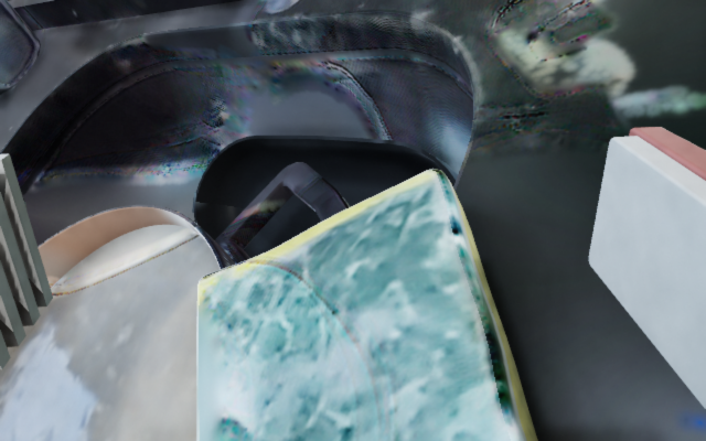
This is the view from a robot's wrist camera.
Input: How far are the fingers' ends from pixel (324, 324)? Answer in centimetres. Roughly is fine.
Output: 8 centimetres.
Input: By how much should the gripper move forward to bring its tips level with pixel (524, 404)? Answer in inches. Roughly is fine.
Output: 1 inch.
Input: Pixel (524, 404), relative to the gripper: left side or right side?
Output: Right.
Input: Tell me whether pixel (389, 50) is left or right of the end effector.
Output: Right.
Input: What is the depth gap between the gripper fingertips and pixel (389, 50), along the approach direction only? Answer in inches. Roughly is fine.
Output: 8 inches.
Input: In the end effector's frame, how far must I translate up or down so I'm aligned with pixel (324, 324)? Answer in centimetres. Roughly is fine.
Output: In the gripper's frame, the vertical correction needed to align with pixel (324, 324) is 6 centimetres down.
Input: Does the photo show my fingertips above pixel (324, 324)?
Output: Yes.
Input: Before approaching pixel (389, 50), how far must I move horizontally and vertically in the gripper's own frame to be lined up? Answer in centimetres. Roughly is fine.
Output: Go 3 centimetres to the right and 2 centimetres down.
